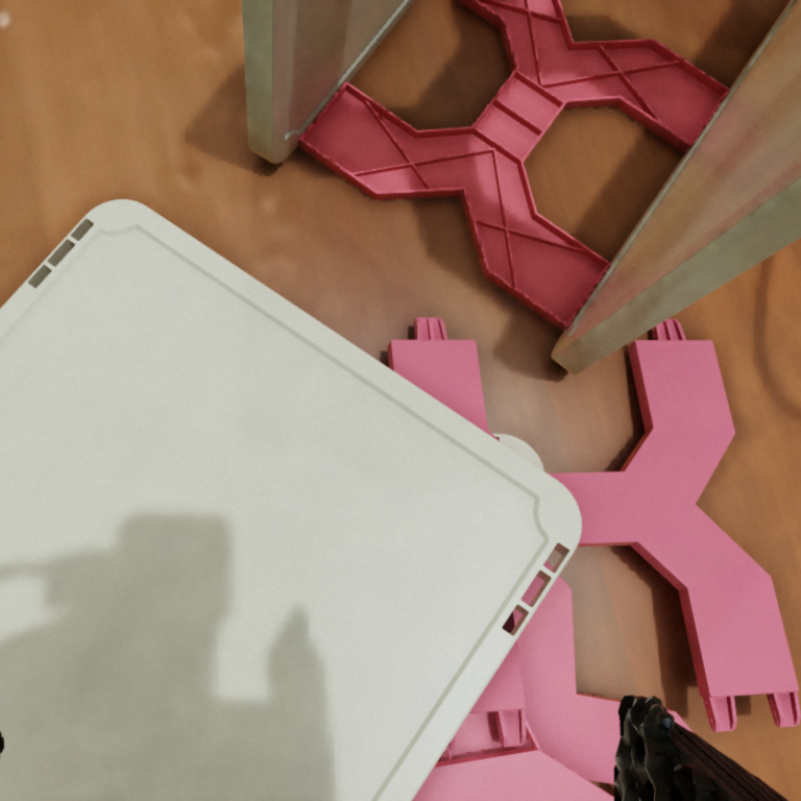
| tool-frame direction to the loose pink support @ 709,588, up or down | Down. |
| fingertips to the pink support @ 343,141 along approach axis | 36.0 centimetres. |
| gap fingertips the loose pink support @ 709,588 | 31.4 centimetres. |
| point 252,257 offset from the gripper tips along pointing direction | 32.4 centimetres. |
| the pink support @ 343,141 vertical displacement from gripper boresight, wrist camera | 3.8 centimetres up. |
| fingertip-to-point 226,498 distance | 24.7 centimetres. |
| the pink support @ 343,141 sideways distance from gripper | 0.6 centimetres right. |
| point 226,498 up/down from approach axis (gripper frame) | 9.5 centimetres down. |
